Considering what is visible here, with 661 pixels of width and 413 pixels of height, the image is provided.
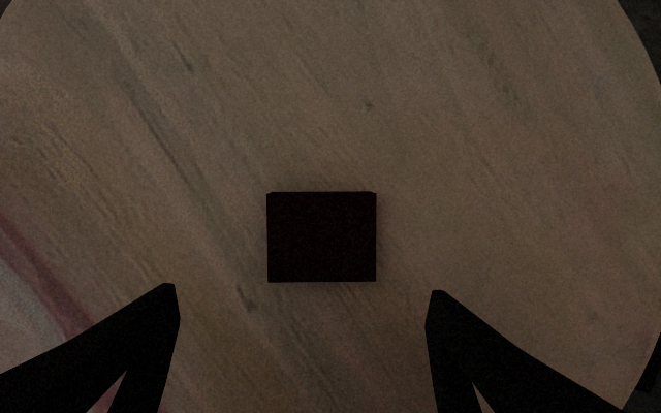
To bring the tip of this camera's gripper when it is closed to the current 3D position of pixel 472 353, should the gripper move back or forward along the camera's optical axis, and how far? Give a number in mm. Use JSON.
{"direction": "back", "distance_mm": 30}

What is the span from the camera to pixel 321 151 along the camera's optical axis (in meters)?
0.175

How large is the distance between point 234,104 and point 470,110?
0.324 feet

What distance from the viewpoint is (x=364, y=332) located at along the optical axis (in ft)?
0.595

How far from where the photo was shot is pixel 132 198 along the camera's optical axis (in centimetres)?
17.5

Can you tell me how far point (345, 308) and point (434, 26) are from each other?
0.409 feet

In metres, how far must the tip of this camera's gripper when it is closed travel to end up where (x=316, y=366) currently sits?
0.081

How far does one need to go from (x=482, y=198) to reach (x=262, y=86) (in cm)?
10.5

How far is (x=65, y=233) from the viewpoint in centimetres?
17.5

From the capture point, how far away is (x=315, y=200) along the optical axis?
6.52 inches

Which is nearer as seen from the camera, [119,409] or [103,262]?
[119,409]

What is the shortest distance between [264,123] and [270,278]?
0.064 meters

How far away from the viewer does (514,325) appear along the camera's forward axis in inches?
7.19

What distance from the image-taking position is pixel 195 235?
6.95 inches

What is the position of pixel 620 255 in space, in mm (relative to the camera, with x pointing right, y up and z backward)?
(126, -21, -181)

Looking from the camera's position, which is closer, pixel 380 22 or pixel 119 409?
pixel 119 409

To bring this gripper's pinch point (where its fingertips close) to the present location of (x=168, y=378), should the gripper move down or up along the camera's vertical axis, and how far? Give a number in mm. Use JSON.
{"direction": "down", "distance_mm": 48}

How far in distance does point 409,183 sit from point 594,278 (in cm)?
9.2

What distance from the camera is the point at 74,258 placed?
6.94 inches

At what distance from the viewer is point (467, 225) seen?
0.587 feet

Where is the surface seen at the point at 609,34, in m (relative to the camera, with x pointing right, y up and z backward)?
(0.117, 0.072, -0.174)

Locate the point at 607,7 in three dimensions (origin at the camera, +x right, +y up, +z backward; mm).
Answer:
(116, 83, -173)

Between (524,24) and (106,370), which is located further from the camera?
(524,24)

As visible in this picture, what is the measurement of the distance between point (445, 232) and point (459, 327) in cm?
9.1

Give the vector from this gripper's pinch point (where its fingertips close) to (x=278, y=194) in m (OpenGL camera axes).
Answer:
(-0.014, 0.031, -0.051)
